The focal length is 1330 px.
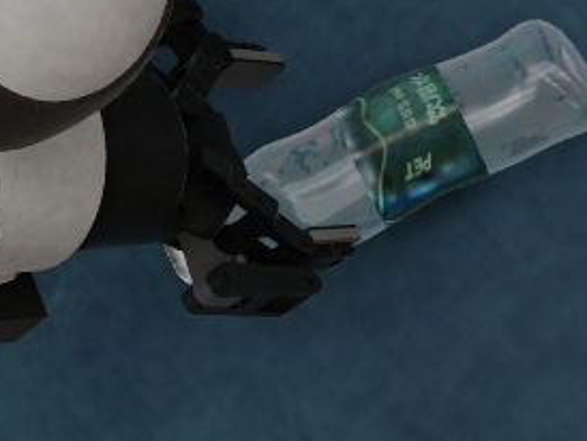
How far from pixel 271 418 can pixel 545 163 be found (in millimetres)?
194

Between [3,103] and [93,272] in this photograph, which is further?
[93,272]

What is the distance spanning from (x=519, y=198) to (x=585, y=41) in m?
0.09

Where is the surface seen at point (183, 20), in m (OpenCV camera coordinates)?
(-0.048, -0.087, 0.602)

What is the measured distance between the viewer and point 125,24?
350mm

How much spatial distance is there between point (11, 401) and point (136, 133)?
10.71 inches

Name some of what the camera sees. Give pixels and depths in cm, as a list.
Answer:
- clear water bottle (427, 138): 64.0 cm

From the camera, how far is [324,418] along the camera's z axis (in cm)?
68.5

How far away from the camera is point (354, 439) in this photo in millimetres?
679

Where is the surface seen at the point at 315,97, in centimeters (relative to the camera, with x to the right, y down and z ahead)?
(1.2, -6.6, 72.2)

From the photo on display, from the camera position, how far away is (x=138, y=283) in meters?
0.72

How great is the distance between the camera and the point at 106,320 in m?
0.72

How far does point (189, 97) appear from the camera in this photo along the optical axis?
22.25 inches

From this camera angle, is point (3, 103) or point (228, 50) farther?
point (228, 50)

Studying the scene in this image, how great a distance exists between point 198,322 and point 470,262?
5.81 inches

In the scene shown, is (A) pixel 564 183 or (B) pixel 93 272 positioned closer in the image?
(A) pixel 564 183

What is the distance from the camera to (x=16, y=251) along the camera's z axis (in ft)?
1.56

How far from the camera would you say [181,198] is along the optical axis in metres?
0.54
